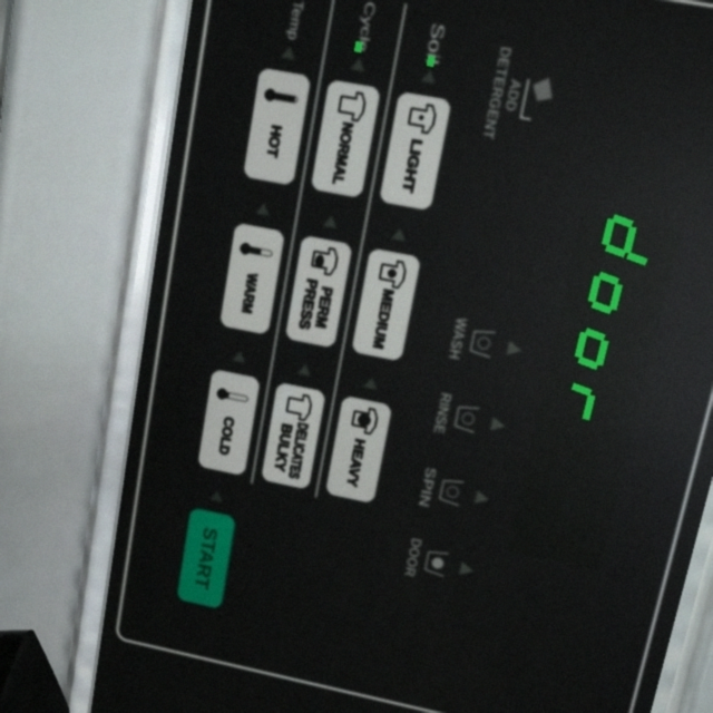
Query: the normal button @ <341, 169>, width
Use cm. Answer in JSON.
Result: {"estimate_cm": 1.1}
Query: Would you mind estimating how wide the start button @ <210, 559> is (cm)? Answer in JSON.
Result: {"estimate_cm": 1.1}
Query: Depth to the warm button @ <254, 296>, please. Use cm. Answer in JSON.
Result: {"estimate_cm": 18.4}
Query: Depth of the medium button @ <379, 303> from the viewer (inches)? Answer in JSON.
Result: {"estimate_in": 7.1}
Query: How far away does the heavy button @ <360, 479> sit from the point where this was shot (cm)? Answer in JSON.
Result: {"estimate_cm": 18.7}
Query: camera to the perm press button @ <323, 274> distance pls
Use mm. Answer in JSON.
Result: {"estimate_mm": 181}
